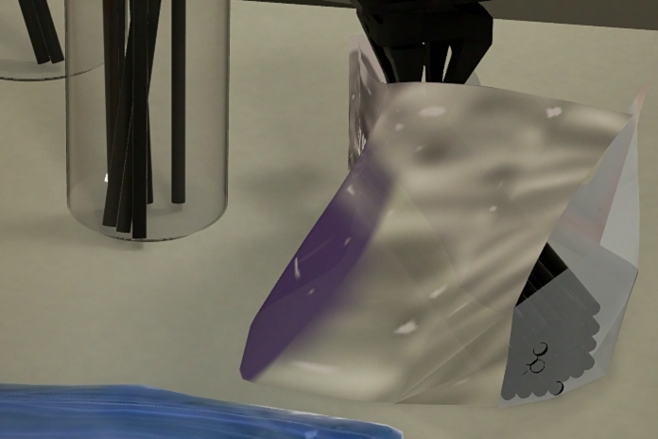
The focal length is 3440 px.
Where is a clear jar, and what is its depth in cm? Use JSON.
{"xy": [134, 128], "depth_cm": 198.6}
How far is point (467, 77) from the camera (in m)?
2.022
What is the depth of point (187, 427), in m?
1.785
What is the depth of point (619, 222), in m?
1.884
